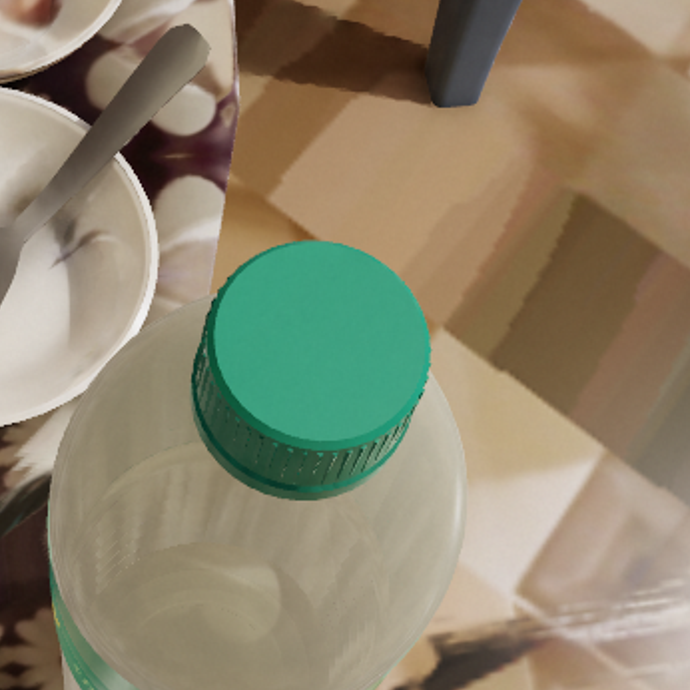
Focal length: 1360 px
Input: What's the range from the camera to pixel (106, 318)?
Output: 43.5 cm
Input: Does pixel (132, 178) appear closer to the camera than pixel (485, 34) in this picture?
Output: yes
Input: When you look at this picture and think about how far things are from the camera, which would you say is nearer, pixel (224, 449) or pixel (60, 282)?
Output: pixel (224, 449)
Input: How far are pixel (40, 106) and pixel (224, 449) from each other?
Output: 26.5 cm
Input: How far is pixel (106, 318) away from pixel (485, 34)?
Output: 55.0 cm
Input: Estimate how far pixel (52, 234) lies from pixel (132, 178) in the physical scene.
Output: 4.0 cm
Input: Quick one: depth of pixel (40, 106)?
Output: 43.9 cm
